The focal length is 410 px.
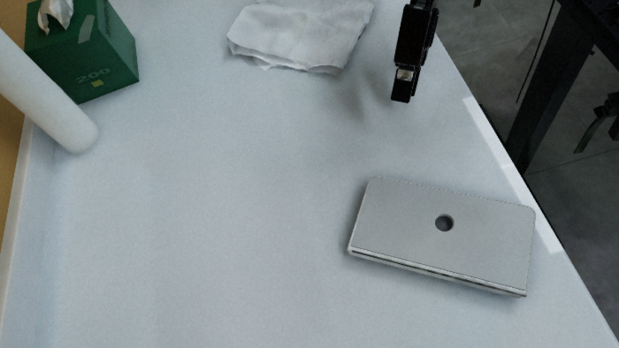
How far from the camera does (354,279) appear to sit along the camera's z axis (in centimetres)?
45.5

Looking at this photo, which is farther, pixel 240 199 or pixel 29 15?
pixel 29 15

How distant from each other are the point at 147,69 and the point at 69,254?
323 mm

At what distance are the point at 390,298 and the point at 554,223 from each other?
3.581ft

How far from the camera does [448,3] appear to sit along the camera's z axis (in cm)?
185.6

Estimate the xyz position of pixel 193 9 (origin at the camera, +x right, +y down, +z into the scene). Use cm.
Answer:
(-21.2, -30.0, 75.2)

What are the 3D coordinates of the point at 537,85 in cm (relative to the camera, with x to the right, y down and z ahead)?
(56.6, -22.1, 101.7)

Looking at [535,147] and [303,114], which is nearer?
[303,114]

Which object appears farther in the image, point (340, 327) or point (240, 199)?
point (240, 199)

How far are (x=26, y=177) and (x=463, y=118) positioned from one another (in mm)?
589

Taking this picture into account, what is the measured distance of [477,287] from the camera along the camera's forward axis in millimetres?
417

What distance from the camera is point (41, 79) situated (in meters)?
0.531

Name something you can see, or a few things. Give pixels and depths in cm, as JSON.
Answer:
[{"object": "tissue", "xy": [49, 4], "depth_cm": 57.0}, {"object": "drip tray", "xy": [390, 234], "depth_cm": 45.0}]

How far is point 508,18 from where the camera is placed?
5.727 feet

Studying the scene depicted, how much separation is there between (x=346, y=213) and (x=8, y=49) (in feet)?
1.454

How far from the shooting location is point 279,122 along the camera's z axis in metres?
0.585

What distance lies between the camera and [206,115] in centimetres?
61.7

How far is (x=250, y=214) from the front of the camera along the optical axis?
520mm
